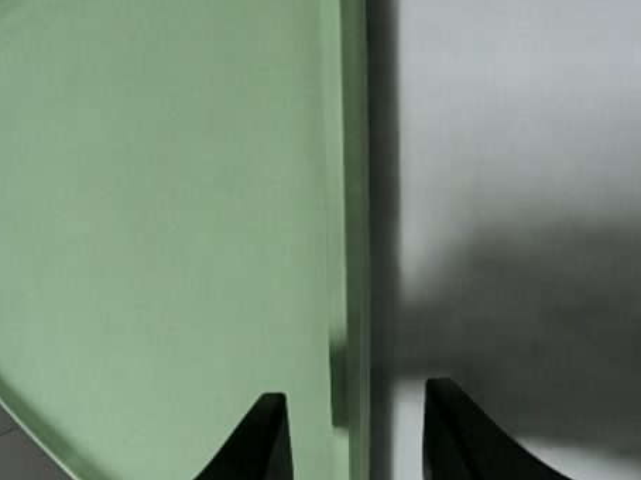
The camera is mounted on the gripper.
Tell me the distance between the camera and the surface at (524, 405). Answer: Depth: 4.4 inches.
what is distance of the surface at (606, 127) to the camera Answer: I'd say 3.5 inches.
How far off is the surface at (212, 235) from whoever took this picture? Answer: The camera is 6.2 inches from the surface at (212, 235).
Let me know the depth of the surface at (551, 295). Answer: Somewhere near 4.0 inches.
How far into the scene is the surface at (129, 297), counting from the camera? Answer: About 7.9 inches from the camera.
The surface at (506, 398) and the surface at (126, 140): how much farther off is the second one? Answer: Close to 2.5 inches.
